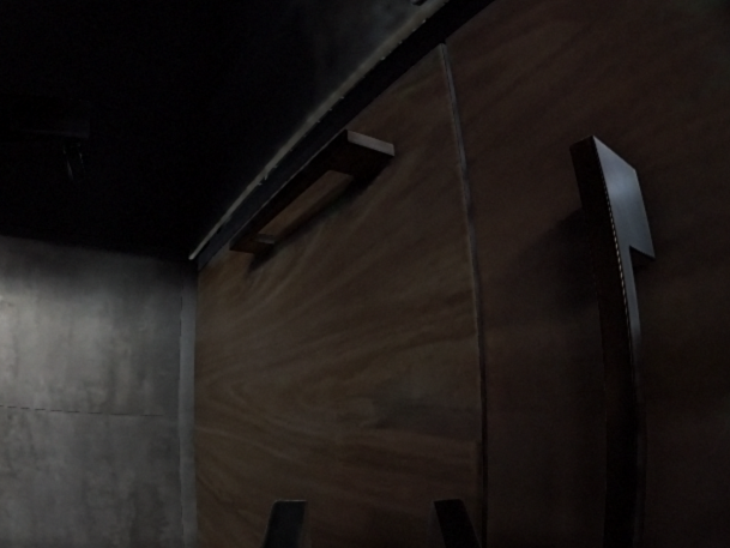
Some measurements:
| range to the spot at pixel (385,419) | 9.4in |
| range to the spot at pixel (229,293) | 20.4in |
| depth to the spot at pixel (204,409) | 22.6in |
